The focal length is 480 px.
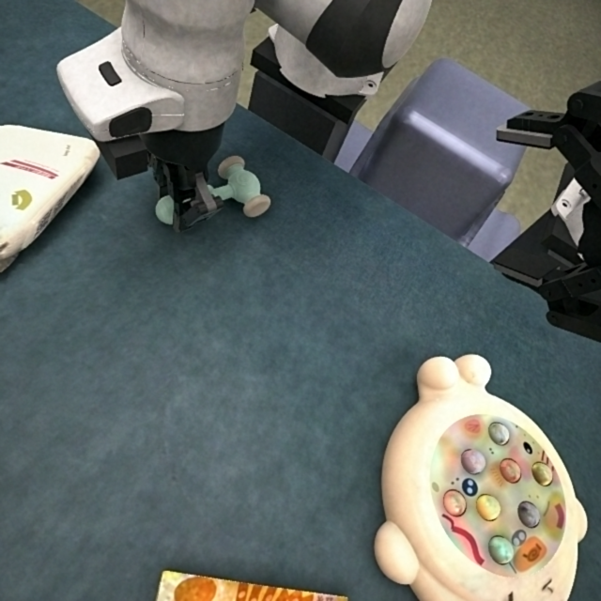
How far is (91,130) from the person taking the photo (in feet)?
1.100

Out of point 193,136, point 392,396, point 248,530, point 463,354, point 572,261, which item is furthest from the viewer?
point 572,261

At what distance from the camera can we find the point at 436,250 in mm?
635

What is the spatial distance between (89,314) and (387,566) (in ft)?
1.199

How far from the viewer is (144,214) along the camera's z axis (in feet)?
1.785

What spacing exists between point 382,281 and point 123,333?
0.997 feet

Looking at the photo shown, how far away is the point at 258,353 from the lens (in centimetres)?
50.3

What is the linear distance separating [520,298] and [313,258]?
0.286m

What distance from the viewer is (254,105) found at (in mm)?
751

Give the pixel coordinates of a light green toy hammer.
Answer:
(256, 202)

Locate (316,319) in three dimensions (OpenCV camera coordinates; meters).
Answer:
(0.018, 0.022, 0.540)

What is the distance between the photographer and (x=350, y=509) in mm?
455

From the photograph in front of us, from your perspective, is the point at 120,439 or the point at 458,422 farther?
the point at 458,422

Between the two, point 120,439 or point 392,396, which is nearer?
point 120,439

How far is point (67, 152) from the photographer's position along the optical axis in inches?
19.52

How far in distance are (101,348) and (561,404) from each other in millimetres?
521

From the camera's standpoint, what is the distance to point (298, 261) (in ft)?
1.869

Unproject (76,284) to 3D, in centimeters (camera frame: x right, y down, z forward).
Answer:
(-22.7, -1.7, 48.6)
